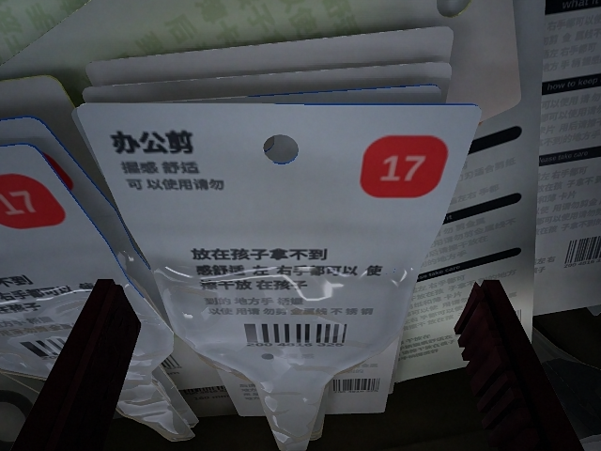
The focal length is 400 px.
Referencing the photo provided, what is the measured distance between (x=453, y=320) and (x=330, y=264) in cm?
11.8

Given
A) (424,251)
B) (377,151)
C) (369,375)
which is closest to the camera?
(377,151)

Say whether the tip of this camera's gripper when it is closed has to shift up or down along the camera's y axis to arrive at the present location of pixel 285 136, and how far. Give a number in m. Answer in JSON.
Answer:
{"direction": "up", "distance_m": 0.044}

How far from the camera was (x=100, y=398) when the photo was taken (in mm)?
95

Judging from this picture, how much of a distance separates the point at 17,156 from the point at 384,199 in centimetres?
8.4

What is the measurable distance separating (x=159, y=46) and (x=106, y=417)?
0.091 metres

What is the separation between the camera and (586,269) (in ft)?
0.700

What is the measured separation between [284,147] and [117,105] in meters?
0.038

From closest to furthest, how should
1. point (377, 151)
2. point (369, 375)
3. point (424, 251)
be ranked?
point (377, 151), point (424, 251), point (369, 375)

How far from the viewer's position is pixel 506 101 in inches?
4.82

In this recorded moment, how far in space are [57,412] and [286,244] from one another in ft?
0.210

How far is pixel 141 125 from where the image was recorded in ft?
0.280

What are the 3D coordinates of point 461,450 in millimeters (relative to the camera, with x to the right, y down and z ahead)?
(92, 129, 230)

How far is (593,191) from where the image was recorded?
0.190 meters

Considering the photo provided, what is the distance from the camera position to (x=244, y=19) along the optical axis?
0.314 ft

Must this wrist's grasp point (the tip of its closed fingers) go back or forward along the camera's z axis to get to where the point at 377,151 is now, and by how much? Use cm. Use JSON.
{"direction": "back", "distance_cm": 2.3}

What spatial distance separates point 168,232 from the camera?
109 millimetres

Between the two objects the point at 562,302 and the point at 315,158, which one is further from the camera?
the point at 562,302

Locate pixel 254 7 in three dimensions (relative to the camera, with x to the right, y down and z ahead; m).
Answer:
(-0.011, -0.051, 0.094)

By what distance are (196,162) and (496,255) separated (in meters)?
0.138

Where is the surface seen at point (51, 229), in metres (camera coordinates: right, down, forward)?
(-0.066, 0.001, 0.106)

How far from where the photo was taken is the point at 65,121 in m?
0.100

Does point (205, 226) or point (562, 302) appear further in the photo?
point (562, 302)

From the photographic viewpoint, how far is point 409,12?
0.099 m

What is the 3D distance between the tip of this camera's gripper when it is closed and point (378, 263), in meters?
0.027

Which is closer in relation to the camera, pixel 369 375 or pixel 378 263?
pixel 378 263

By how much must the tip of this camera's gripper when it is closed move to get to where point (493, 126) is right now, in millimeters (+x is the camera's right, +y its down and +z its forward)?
(63, -55, 18)
